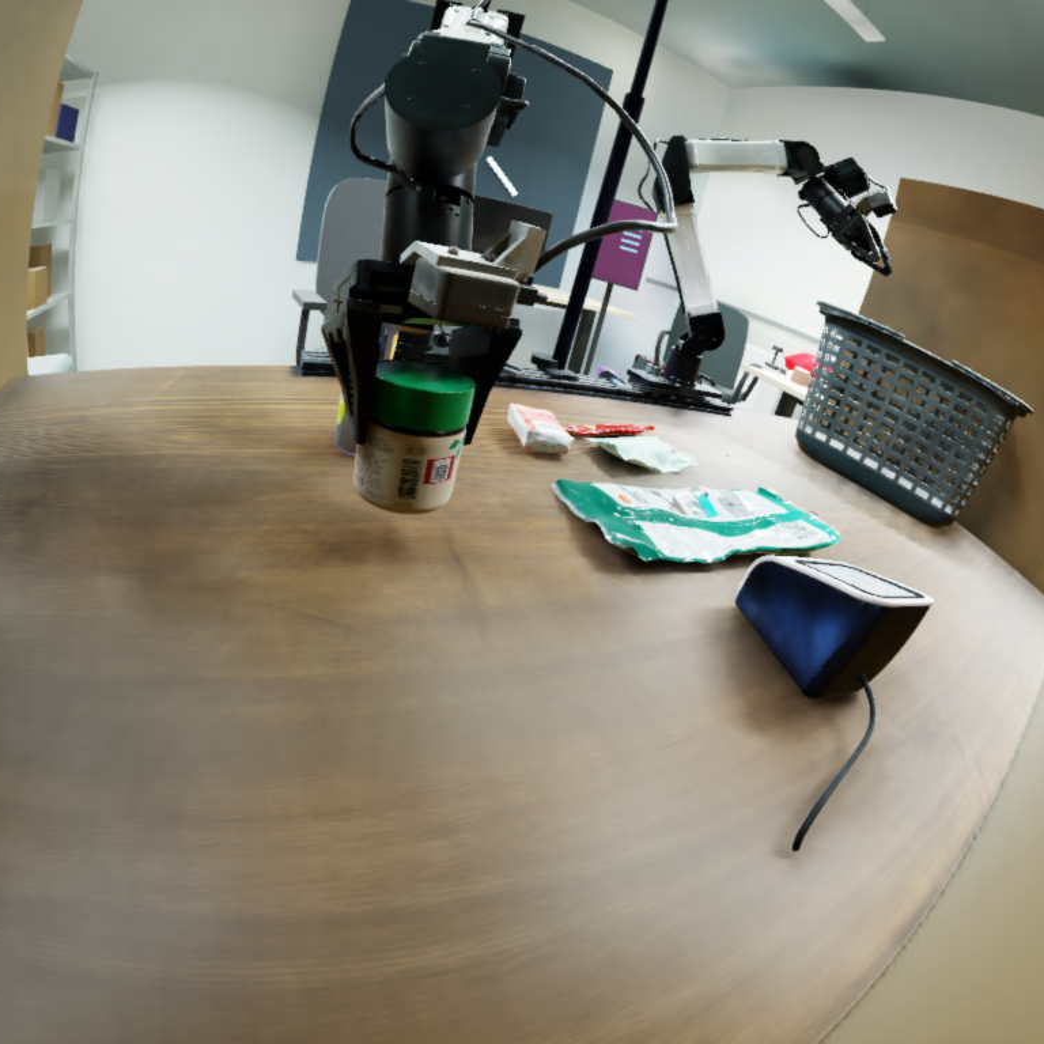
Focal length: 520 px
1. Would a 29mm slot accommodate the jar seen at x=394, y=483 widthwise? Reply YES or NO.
NO
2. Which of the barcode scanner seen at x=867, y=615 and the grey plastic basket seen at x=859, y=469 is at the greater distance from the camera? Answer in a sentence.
The grey plastic basket sits farther back.
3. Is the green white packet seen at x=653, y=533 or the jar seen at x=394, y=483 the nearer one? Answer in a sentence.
It looks like the jar is nearer.
